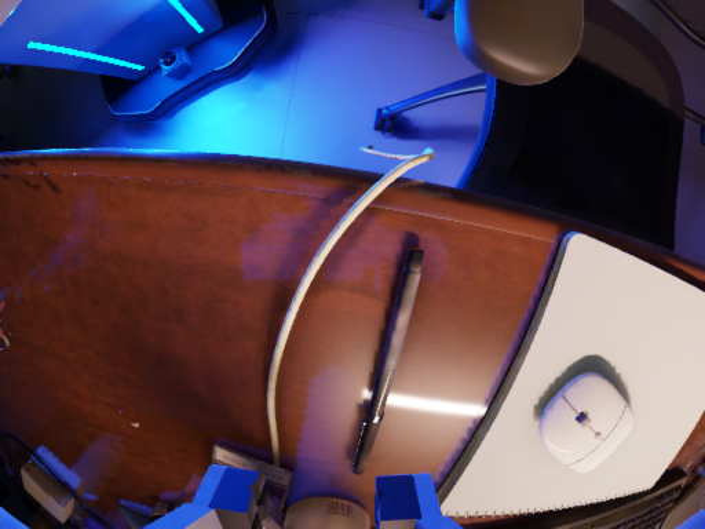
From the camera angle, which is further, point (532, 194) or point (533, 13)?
point (532, 194)

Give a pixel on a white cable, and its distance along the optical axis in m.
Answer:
(327,244), 0.140 m

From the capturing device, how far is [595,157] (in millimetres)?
410

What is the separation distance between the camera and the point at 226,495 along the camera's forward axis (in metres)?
0.064

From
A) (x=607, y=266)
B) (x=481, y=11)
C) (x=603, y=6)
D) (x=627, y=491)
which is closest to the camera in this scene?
(x=607, y=266)

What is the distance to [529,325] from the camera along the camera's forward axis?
16.3cm

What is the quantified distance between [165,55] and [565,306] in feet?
2.918

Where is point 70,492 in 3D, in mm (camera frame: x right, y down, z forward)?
(-349, 282, 232)

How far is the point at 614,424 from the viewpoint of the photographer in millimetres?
151

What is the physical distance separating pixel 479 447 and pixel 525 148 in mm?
400

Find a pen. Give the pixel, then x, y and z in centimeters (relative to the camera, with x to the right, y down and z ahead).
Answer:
(401, 321), at (2.3, 2.7, 15.4)

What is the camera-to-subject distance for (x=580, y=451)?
0.153 m

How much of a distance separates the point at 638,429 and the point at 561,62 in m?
0.300

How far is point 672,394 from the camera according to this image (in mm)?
173

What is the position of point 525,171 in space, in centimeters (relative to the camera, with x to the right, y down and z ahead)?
(24.7, -13.3, 41.6)

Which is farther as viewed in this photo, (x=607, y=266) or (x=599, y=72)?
(x=599, y=72)

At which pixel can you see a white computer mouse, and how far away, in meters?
[570,430], 0.152 meters

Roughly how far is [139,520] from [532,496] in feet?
1.231

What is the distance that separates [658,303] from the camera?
6.02 inches

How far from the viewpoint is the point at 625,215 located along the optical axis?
43.5cm
